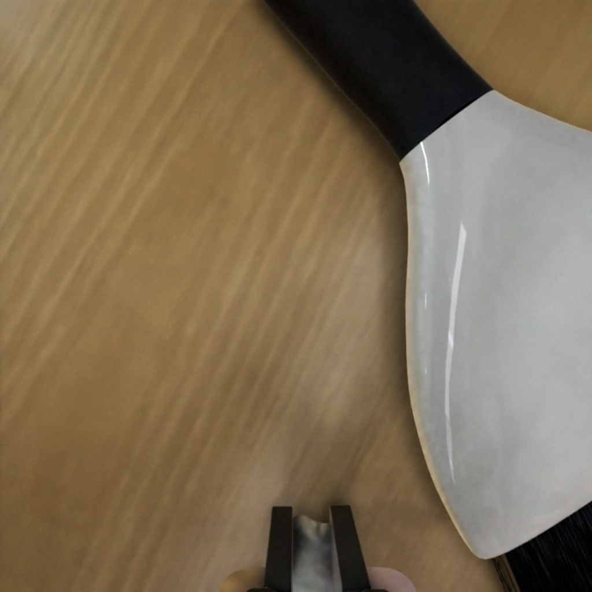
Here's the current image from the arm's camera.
Determine whether point <358, 587> or point <113, 460> is closer to the camera. Answer in a sentence. Answer: Point <358, 587> is closer.
From point <162, 136>, how far is point <83, 547>? Tell me briefly. Answer: Around 0.164 m.
Camera distance of point <162, 136>? Tell me briefly. Answer: Close to 0.144 m.
the depth at point <192, 397>? Tell me briefly. Answer: 0.143 m.
How far away from the viewer does point <83, 547> sit? Answer in a sentence. Answer: It's 0.142 m away.
How far back from the lens is point <181, 478>? Tell me briefly. Answer: 0.143 m, roughly.
Estimate the distance between the camera and point <195, 497>. Tell me briefly. Answer: Estimated at 0.143 m.
